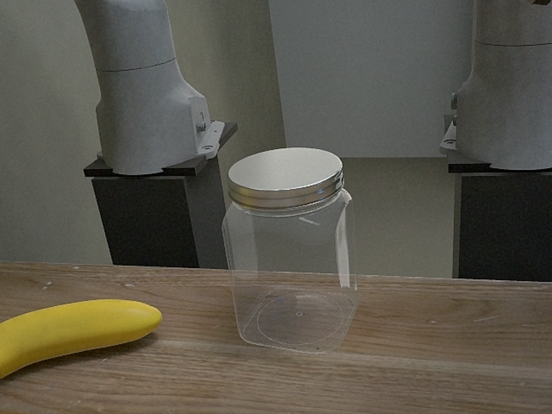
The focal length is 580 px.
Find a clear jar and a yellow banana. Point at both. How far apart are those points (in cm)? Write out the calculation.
Clear jar: at (313, 271), depth ≈ 38.9 cm
Yellow banana: at (86, 329), depth ≈ 43.3 cm
Offset in the image plane ≈ 17.5 cm
Depth offset = 43.3 - 38.9 = 4.4 cm
Straight-line distance = sqrt(offset in the image plane^2 + depth offset^2) = sqrt(17.5^2 + 4.4^2) = 18.0 cm
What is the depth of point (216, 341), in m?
0.448
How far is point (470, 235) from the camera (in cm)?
72.0
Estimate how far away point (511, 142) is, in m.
0.668
